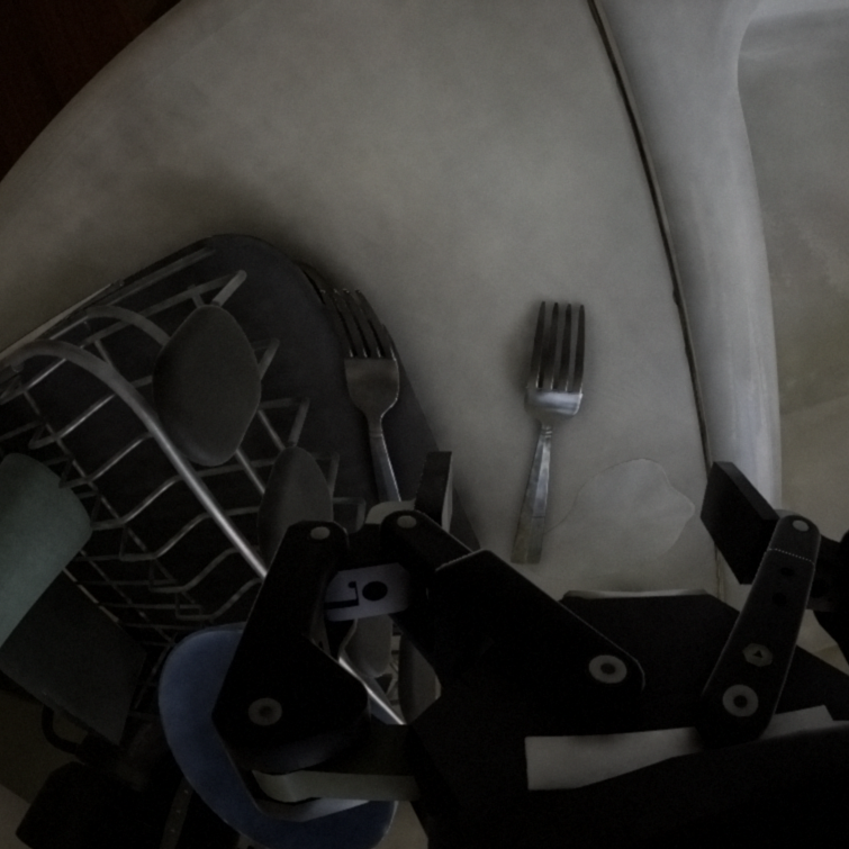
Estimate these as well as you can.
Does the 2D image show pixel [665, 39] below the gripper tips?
No.

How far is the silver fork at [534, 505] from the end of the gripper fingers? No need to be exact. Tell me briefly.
Approximately 15 cm.

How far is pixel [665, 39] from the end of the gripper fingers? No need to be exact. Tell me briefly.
Approximately 16 cm.

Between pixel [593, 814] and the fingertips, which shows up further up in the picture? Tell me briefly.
In the picture, the fingertips appear further up.

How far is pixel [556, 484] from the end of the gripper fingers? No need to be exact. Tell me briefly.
Approximately 14 cm.

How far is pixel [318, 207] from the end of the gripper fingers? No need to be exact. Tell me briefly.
Approximately 16 cm.

